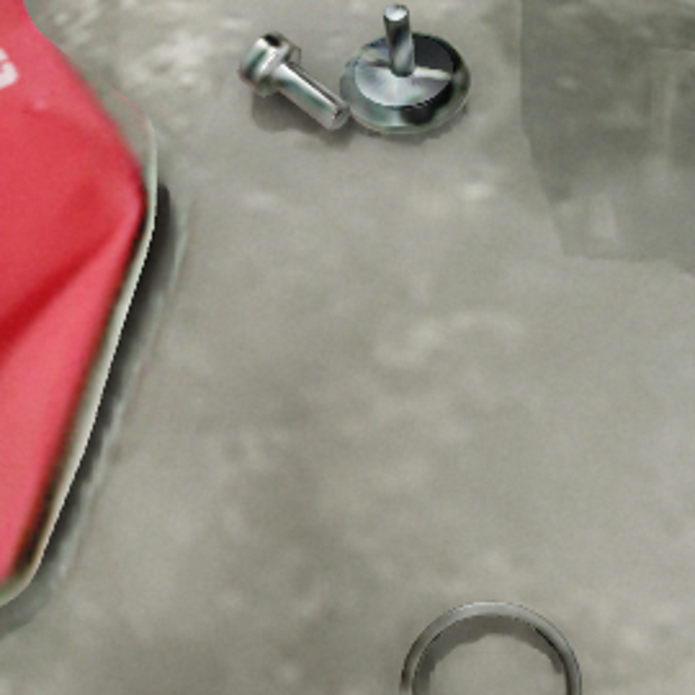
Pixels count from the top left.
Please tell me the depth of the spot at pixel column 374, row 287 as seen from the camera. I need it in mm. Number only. 177
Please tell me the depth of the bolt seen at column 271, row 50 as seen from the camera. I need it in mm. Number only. 187
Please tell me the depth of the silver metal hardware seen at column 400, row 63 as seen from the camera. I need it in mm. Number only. 184
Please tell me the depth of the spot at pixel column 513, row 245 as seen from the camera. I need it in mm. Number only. 175
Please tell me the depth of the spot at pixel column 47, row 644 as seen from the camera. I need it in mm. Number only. 161
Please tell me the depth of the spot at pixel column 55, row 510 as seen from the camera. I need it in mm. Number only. 164
